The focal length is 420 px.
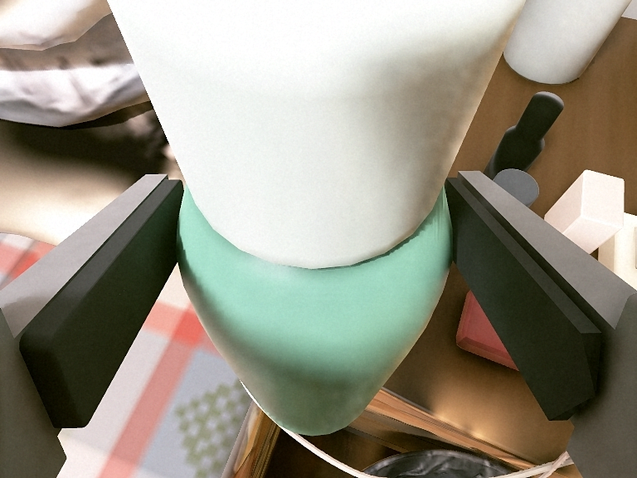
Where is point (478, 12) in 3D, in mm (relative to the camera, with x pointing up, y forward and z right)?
(14, 26, 10)

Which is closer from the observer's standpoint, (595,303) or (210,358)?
(595,303)

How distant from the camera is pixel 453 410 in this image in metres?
0.258

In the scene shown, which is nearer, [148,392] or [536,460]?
[536,460]

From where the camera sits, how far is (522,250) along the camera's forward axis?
5.3cm

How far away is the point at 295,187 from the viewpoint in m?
0.035

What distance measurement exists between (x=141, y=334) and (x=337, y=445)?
0.452 metres

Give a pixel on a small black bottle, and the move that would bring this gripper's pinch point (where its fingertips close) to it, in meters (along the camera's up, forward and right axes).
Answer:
[514,143], offset (0.062, 0.218, 0.142)

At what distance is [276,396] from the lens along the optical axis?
0.085 metres

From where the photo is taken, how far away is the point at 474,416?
25.7 cm

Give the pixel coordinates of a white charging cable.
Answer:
(297, 438)

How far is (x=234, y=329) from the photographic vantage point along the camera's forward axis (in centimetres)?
6.1

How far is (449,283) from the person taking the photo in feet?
0.982

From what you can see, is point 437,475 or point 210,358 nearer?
point 210,358

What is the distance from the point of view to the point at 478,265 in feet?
0.206

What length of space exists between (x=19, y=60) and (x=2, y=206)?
118 millimetres

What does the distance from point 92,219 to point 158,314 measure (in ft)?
1.020

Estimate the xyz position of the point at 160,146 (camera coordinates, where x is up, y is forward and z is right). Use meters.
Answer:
(0.081, 0.365, -0.138)

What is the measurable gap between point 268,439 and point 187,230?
0.415 m
